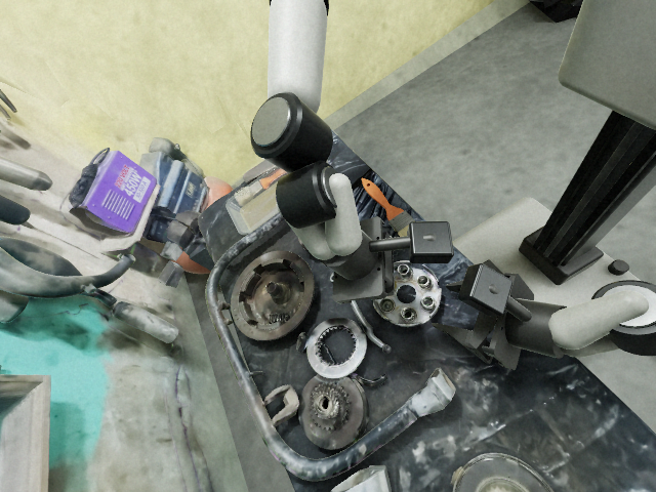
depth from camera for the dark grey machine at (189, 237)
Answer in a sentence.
In this image, the depth of the dark grey machine at (189, 237) is roughly 114.4 cm.
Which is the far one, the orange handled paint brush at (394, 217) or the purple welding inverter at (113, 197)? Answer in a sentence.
As for the orange handled paint brush at (394, 217) and the purple welding inverter at (113, 197), the farther away is the purple welding inverter.
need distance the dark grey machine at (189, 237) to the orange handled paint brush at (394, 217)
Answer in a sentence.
The actual distance between the dark grey machine at (189, 237) and the orange handled paint brush at (394, 217) is close to 90.5 cm.
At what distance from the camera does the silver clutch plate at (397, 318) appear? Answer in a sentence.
The range from the camera to the silver clutch plate at (397, 318) is 46.1 cm.
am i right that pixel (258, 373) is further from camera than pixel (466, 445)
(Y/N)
Y
